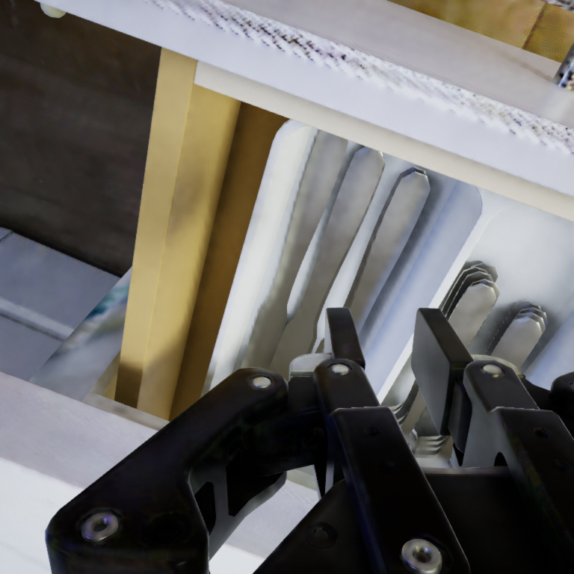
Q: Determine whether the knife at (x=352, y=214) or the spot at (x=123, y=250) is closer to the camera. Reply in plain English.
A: Comparing the knife at (x=352, y=214) and the spot at (x=123, y=250), the smaller distance from the camera belongs to the knife at (x=352, y=214).
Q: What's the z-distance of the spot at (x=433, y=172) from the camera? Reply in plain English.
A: The spot at (x=433, y=172) lies at roughly 282 mm from the camera.
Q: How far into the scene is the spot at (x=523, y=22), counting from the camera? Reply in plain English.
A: The picture puts the spot at (x=523, y=22) at a depth of 873 mm.
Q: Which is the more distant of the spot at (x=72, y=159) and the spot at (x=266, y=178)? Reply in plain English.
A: Of the spot at (x=72, y=159) and the spot at (x=266, y=178), the one sitting further away is the spot at (x=72, y=159).
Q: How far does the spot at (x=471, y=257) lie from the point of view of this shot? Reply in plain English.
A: The camera is separated from the spot at (x=471, y=257) by 303 mm.
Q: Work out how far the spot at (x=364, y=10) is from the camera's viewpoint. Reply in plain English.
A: The distance between the lens and the spot at (x=364, y=10) is 233 mm.
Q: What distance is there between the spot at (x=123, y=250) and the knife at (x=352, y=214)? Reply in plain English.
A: A straight line from the spot at (x=123, y=250) to the knife at (x=352, y=214) would be 1089 mm long.
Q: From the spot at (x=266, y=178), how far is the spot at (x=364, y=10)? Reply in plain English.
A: The spot at (x=266, y=178) and the spot at (x=364, y=10) are 83 mm apart.
